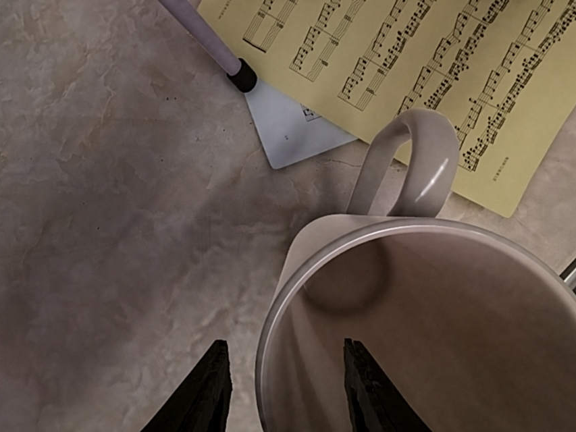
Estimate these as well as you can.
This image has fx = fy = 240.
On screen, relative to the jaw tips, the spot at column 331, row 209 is higher.
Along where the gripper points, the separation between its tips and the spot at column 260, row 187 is 134 mm.
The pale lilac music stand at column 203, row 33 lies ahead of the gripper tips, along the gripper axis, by 125 mm.
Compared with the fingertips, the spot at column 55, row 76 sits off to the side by 211 mm left.
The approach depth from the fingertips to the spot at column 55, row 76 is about 180 mm.
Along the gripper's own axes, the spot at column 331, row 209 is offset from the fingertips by 36 mm right, 7 mm up and 125 mm forward.
